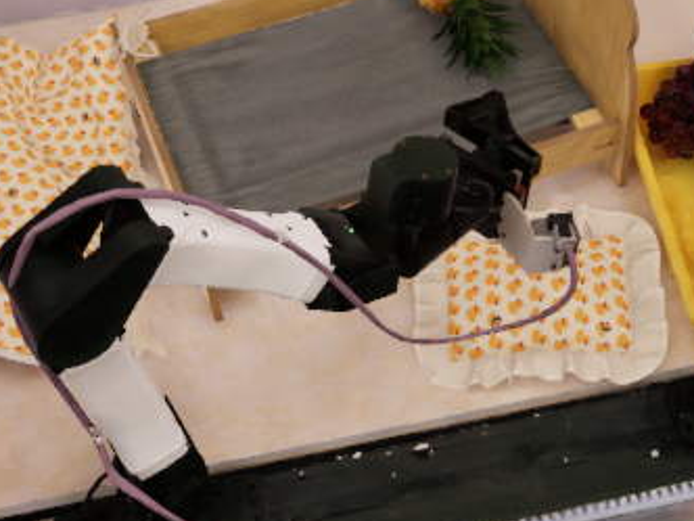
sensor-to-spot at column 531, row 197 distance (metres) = 1.54
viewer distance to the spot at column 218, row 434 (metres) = 1.38
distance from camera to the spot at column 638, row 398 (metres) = 1.36
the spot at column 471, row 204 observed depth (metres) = 1.19
